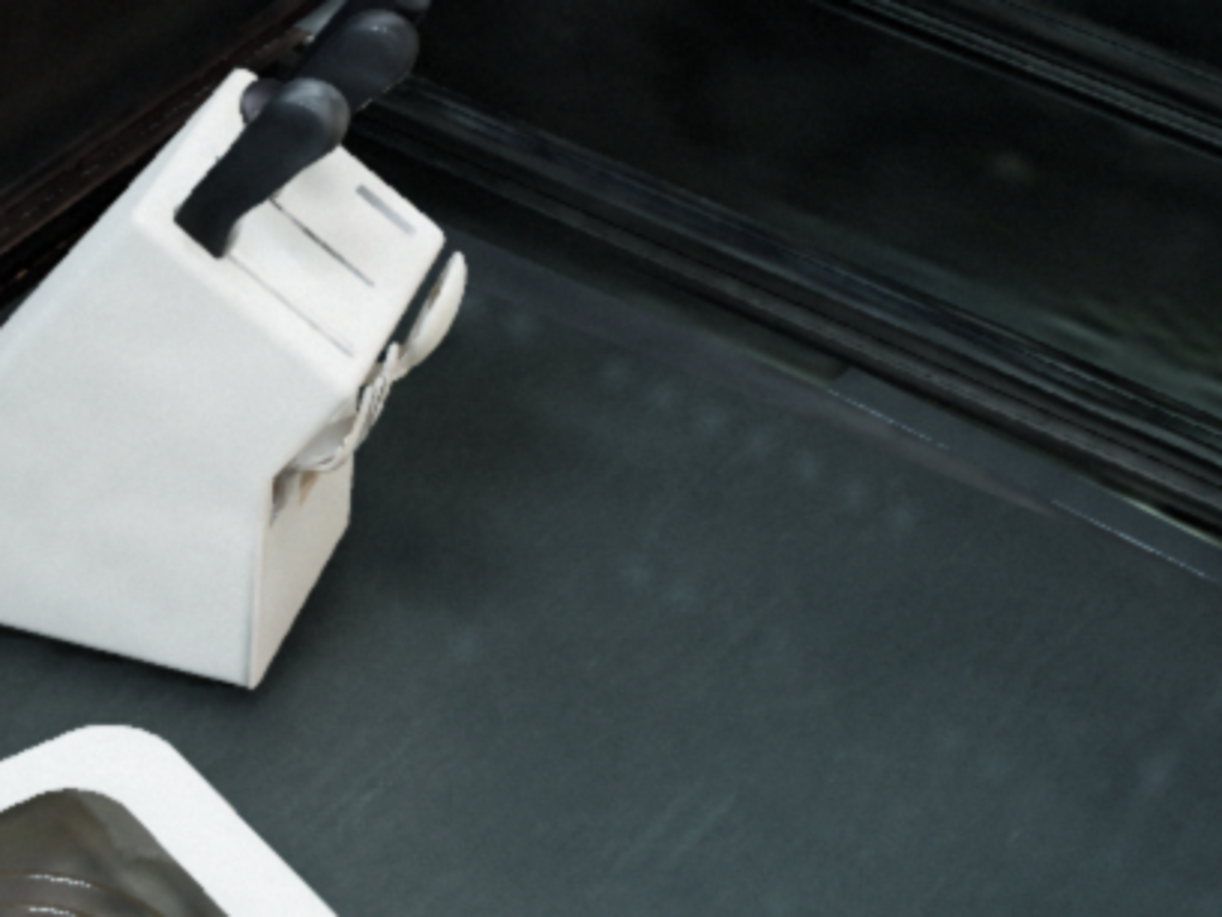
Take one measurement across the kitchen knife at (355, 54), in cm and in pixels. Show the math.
Physical span ≈ 1.7 cm
Opposite edges: (334, 33), (389, 88)
Span in pixels = √((389 − 334)² + (88 − 33)²) = 78 px
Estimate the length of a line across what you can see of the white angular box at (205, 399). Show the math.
Physical span ≈ 14.2 cm
Opposite edges: (31, 632), (374, 175)
Span in pixels = √((374 − 31)² + (632 − 175)²) = 571 px
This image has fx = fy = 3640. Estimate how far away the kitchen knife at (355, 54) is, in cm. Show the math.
Distance = focal length × physical span ÷ span in pixels = 3640 × 1.7 ÷ 78 = 79.3 cm
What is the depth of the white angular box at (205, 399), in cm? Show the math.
Distance = focal length × physical span ÷ span in pixels = 3640 × 14.2 ÷ 571 = 90.5 cm
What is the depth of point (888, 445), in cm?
100.3
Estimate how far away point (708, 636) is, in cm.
93.2
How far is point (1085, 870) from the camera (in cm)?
87.7
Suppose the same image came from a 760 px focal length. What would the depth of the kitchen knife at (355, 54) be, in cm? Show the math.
Distance = focal length × physical span ÷ span in pixels = 760 × 1.7 ÷ 78 = 16.6 cm
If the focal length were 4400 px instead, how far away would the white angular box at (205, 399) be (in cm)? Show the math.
Distance = focal length × physical span ÷ span in pixels = 4400 × 14.2 ÷ 571 = 109.4 cm
